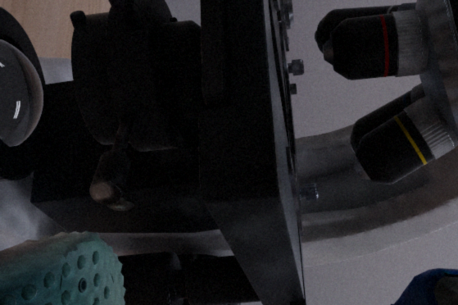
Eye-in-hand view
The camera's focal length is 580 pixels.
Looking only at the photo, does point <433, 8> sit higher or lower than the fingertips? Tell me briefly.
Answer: In the photo, point <433, 8> appears higher than the fingertips.
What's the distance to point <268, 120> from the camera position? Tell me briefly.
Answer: Depth: 5.0 inches.
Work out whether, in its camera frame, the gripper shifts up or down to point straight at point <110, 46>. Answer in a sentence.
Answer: Go up.
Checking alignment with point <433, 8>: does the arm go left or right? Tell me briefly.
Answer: From what I can see, right.
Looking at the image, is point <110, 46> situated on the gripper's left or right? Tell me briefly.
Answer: Left, I think.
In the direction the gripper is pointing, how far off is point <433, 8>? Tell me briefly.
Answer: Point <433, 8>: 4.6 inches.
